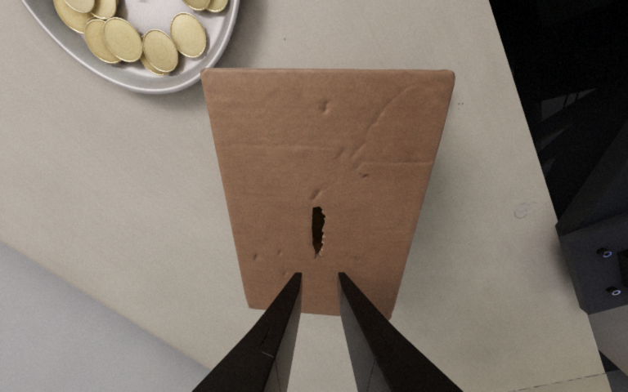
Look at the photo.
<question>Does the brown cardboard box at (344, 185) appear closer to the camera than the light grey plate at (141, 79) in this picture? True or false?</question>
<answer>True</answer>
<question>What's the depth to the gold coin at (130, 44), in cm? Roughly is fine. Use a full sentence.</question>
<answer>The gold coin at (130, 44) is at a depth of 18 cm.</answer>
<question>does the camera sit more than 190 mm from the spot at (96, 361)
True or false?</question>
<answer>True</answer>
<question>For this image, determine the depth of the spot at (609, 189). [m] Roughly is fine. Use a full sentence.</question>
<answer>The spot at (609, 189) lies at roughly 0.19 m from the camera.</answer>
